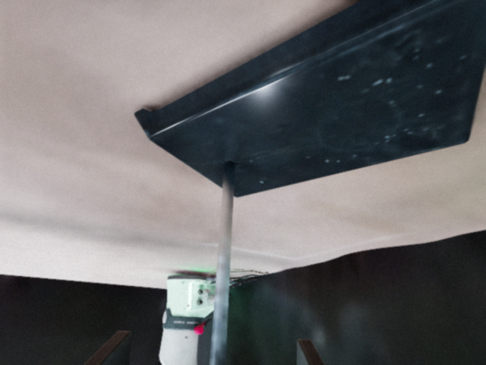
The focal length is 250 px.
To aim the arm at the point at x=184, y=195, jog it 5.6 centimeters left and 9.3 centimeters up.
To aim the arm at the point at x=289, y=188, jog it 6.9 centimeters right and 10.0 centimeters up.
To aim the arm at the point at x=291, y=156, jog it 5.3 centimeters right and 11.6 centimeters up.
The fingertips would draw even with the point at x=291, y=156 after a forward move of 3.9 centimeters.
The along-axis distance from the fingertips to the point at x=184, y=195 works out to 16.4 centimeters.
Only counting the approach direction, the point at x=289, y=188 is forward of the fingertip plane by 13.3 centimeters.
